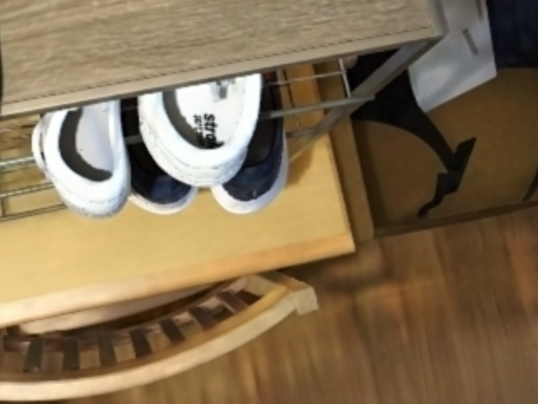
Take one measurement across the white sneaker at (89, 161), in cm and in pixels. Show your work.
True size ≈ 7.1 cm
Endpoints: (47, 168), (128, 156)
Size in the image = √((128 − 47)² + (168 − 156)²) = 82 px
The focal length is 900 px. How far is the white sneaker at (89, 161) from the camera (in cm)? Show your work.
Depth = focal length × true size / size in the image = 900 × 7.1 / 82 = 77.9 cm
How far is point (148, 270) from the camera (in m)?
1.267
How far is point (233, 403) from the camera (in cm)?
200.1
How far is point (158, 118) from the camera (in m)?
0.800
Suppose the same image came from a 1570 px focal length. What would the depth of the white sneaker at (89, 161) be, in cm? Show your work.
Depth = focal length × true size / size in the image = 1570 × 7.1 / 82 = 135.9 cm
